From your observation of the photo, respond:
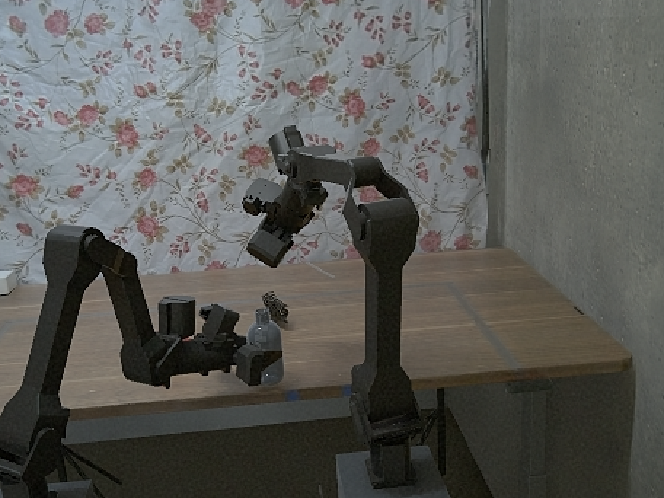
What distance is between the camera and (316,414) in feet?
9.812

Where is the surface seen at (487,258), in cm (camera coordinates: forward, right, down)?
(201.7, 41.0, 2.5)

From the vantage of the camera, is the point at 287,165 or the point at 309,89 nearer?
the point at 287,165

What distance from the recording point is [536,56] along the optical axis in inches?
71.51

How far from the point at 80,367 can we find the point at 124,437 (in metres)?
1.558

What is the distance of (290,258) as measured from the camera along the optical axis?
2.072 meters

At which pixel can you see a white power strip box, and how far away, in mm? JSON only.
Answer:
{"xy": [2, 280], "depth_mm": 1920}

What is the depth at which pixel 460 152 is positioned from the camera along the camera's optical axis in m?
2.033

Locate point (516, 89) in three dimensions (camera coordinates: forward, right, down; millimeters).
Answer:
(1979, 478, -414)

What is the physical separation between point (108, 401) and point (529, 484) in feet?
3.566

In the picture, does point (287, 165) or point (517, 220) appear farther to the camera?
point (517, 220)

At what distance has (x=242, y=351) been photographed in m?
1.263

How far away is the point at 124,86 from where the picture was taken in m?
1.925

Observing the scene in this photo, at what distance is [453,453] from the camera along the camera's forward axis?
2716 mm

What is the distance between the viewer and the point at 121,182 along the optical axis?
1978 mm

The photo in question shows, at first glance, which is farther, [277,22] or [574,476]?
[277,22]

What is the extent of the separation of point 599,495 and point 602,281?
46.5 centimetres

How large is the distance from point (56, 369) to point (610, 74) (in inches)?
43.38

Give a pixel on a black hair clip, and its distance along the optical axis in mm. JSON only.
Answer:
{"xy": [275, 315], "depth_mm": 1610}
